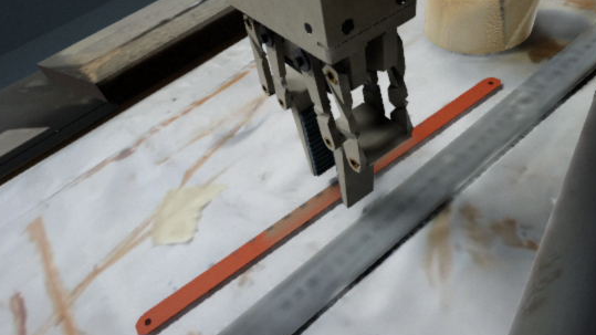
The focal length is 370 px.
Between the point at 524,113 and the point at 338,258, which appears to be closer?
the point at 338,258

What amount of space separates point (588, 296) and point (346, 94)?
0.304ft

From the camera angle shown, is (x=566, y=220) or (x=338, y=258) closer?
(x=566, y=220)

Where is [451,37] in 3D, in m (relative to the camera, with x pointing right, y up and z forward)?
(0.126, 0.107, 0.306)

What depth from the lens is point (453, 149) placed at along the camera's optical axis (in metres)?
0.245

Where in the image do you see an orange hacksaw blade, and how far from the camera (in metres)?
(166, 313), 0.210 metres

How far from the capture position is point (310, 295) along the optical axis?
20.1 centimetres

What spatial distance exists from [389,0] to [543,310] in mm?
104

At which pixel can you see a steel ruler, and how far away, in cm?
[393, 226], 21.8 cm

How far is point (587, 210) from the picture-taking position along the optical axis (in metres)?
0.120

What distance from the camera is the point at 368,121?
17.2cm

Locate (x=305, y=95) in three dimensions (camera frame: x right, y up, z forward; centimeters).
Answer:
(0.4, 3.9, 20.1)

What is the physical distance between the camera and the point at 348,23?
0.384 ft

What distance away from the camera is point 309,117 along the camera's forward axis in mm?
209

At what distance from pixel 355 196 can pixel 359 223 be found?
0.017 metres

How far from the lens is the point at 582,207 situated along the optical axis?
4.85 inches

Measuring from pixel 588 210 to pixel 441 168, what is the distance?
0.119 m

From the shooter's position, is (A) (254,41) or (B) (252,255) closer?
(A) (254,41)

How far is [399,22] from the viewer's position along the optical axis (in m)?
0.130
